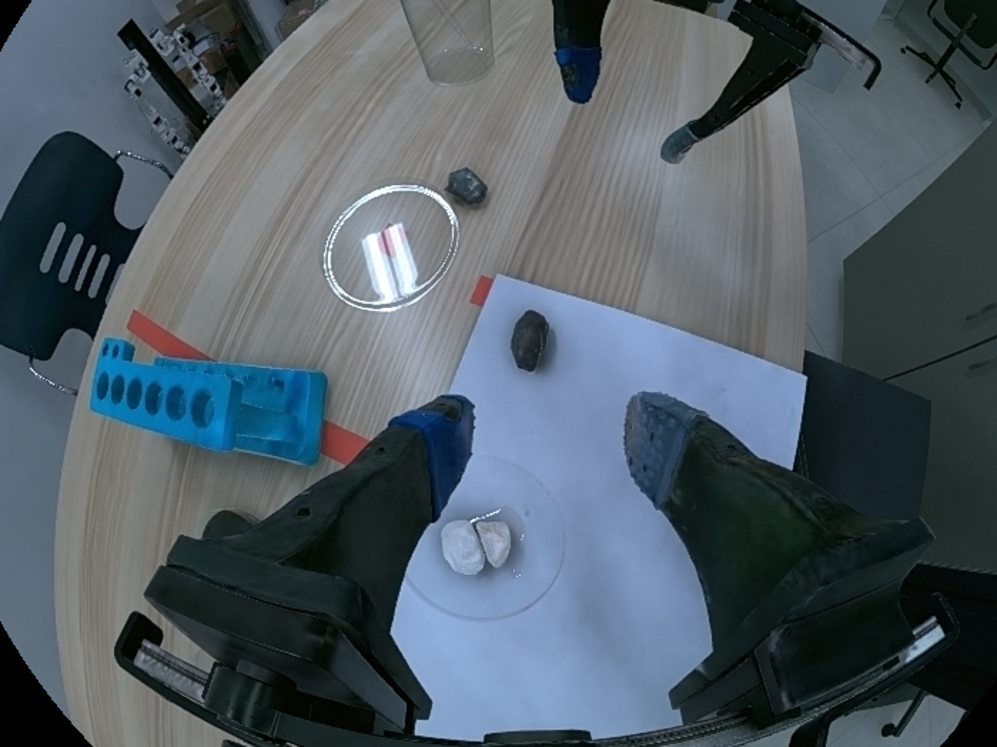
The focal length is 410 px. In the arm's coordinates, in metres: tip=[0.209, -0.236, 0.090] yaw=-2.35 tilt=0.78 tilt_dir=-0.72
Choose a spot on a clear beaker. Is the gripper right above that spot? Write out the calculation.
Clear beaker: at (448, 19)
Where the gripper would land: (544, 427)
Error right in the image ≈ -0.061 m
Error up in the image ≈ 0.273 m
Image right, in the arm's axes = (cos(yaw), sin(yaw)) = (cos(-2.35), sin(-2.35)) = (-0.703, -0.711)
Image up, in the arm's axes = (-sin(yaw), cos(yaw)) = (0.711, -0.703)
Move = error right × image right + error up × image up = -0.061 × (-0.703, -0.711) + 0.273 × (0.711, -0.703) = (0.237, -0.149) m
New position = tip + move = (0.209, -0.236) + (0.237, -0.149) = (0.446, -0.385) m
Length of the move = √(0.237² + (-0.149)²) = 0.280 m
Lined up (within 0.02 m)? 0.280 ≥ 0.02, so no
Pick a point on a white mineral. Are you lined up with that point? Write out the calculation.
White mineral: at (465, 539)
Where the gripper would land: (544, 427)
Error right in the image ≈ -0.039 m
Error up in the image ≈ -0.059 m
Image right, in the arm's axes = (cos(yaw), sin(yaw)) = (cos(-2.35), sin(-2.35)) = (-0.703, -0.711)
Image up, in the arm's axes = (-sin(yaw), cos(yaw)) = (0.711, -0.703)
Move = error right × image right + error up × image up = -0.039 × (-0.703, -0.711) + (-0.059) × (0.711, -0.703) = (-0.015, 0.069) m
New position = tip + move = (0.209, -0.236) + (-0.015, 0.069) = (0.194, -0.167) m
Length of the move = √((-0.015)² + 0.069²) = 0.071 m
Lined up (within 0.02 m)? 0.071 ≥ 0.02, so no
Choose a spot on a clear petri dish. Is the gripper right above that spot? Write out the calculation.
Clear petri dish: at (365, 254)
Where the gripper would land: (544, 427)
Error right in the image ≈ -0.115 m
Error up in the image ≈ 0.109 m
Image right, in the arm's axes = (cos(yaw), sin(yaw)) = (cos(-2.35), sin(-2.35)) = (-0.703, -0.711)
Image up, in the arm's axes = (-sin(yaw), cos(yaw)) = (0.711, -0.703)
Move = error right × image right + error up × image up = -0.115 × (-0.703, -0.711) + 0.109 × (0.711, -0.703) = (0.158, 0.005) m
New position = tip + move = (0.209, -0.236) + (0.158, 0.005) = (0.367, -0.231) m
Length of the move = √(0.158² + 0.005²) = 0.158 m
Lined up (within 0.02 m)? 0.158 ≥ 0.02, so no
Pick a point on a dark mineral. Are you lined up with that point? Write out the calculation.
Dark mineral: at (525, 349)
Where the gripper would land: (544, 427)
Error right in the image ≈ -0.009 m
Error up in the image ≈ 0.038 m
Image right, in the arm's axes = (cos(yaw), sin(yaw)) = (cos(-2.35), sin(-2.35)) = (-0.703, -0.711)
Image up, in the arm's axes = (-sin(yaw), cos(yaw)) = (0.711, -0.703)
Move = error right × image right + error up × image up = -0.009 × (-0.703, -0.711) + 0.038 × (0.711, -0.703) = (0.033, -0.020) m
New position = tip + move = (0.209, -0.236) + (0.033, -0.020) = (0.242, -0.256) m
Length of the move = √(0.033² + (-0.020)²) = 0.039 m
Lined up (within 0.02 m)? 0.039 ≥ 0.02, so no
